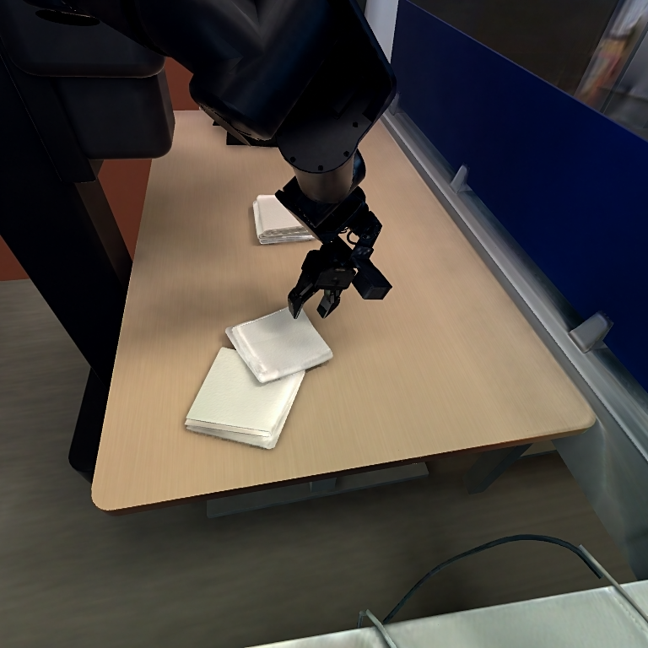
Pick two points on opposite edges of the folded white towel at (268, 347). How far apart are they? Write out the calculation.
Real size ≈ 15.9 cm
Edges: (241, 357), (316, 331)
Size in the image = √((316 − 241)² + (357 − 331)²) = 79 px
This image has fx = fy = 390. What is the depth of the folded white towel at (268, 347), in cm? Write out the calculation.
Distance = focal length × real size ÷ size in the image = 390 × 15.9 ÷ 79 = 78.5 cm
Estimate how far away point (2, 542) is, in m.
1.171
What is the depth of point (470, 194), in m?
1.099
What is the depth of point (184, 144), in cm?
137.8
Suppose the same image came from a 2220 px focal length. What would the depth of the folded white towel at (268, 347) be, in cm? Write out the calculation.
Distance = focal length × real size ÷ size in the image = 2220 × 15.9 ÷ 79 = 446.8 cm
